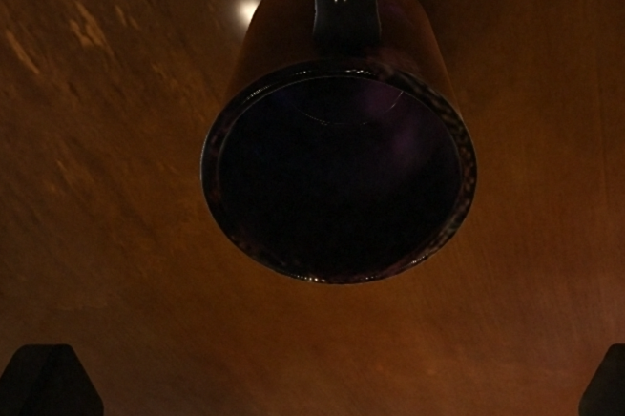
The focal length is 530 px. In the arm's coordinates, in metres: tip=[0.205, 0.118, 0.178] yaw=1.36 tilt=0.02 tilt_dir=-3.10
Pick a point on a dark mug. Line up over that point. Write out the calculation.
Dark mug: at (309, 120)
Spot straight below the gripper: (342, 19)
Gap right in the image ≈ -0.016 m
Gap up in the image ≈ -0.046 m
Image right, in the arm's axes = (cos(yaw), sin(yaw)) = (cos(1.36), sin(1.36)) = (0.209, 0.978)
Image up, in the arm's axes = (-sin(yaw), cos(yaw)) = (-0.978, 0.209)
Move = gap right × image right + gap up × image up = -0.016 × (0.209, 0.978) + (-0.046) × (-0.978, 0.209) = (0.042, -0.025) m
Goal = tip + move = (0.205, 0.118) + (0.042, -0.025) = (0.247, 0.093) m
Length of the move = √(0.042² + (-0.025)²) = 0.049 m
Lined up before moving (within 0.02 m)? 0.049 ≥ 0.02, so no
